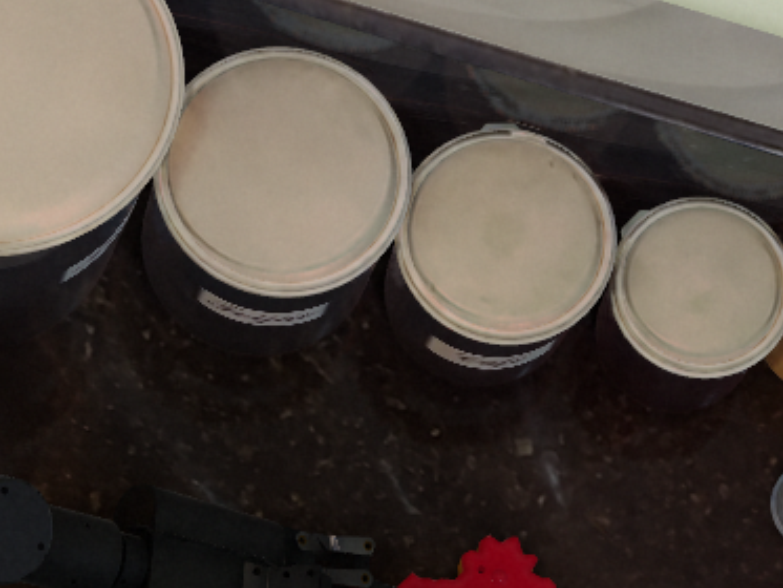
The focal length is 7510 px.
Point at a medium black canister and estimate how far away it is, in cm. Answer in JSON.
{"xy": [318, 196], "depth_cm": 436.0}
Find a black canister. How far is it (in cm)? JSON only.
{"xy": [733, 303], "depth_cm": 442.5}
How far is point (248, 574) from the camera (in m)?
4.307
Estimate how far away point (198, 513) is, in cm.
429.7
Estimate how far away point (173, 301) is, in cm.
445.3
